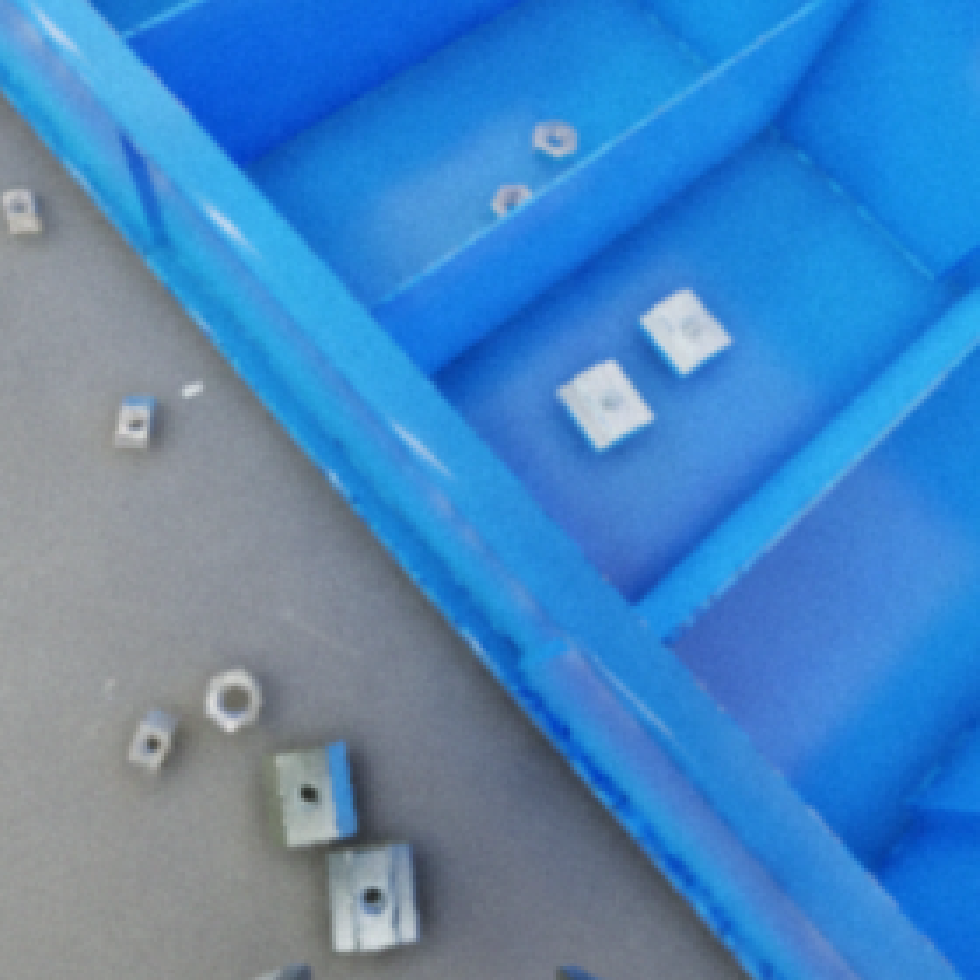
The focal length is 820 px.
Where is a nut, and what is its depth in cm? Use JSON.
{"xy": [386, 932], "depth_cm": 17.4}
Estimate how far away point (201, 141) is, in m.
0.140
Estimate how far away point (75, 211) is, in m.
0.231
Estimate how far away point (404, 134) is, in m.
0.245
